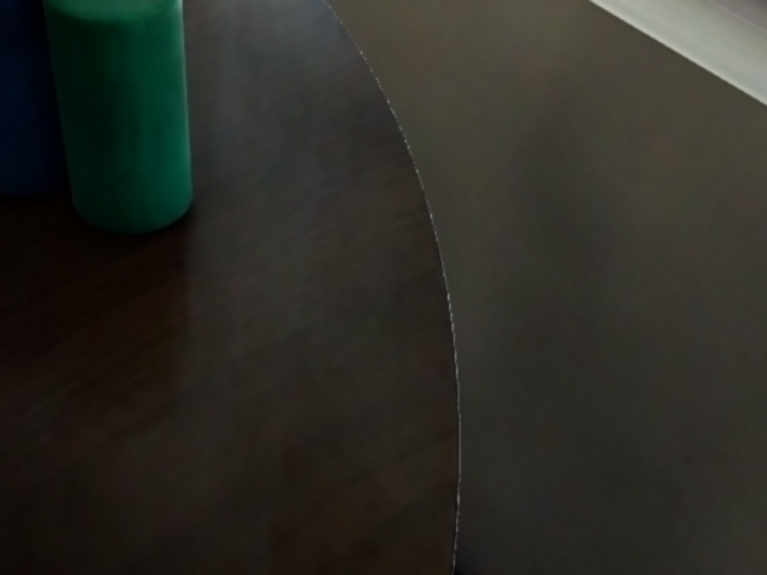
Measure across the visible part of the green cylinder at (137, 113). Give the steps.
Actual size ≈ 2.8 cm
Opposite edges: (61, 118), (187, 111)
Size in the image = sqrt((187 - 61)^2 + (118 - 111)^2) = 126 px
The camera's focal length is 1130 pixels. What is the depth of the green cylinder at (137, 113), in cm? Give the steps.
Depth = focal length * actual size / size in the image = 1130 * 2.8 / 126 = 25.1 cm
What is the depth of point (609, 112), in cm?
81.8
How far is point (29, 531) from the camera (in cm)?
21.2
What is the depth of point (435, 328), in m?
0.260
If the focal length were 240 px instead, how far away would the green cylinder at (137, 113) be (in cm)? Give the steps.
Depth = focal length * actual size / size in the image = 240 * 2.8 / 126 = 5.3 cm
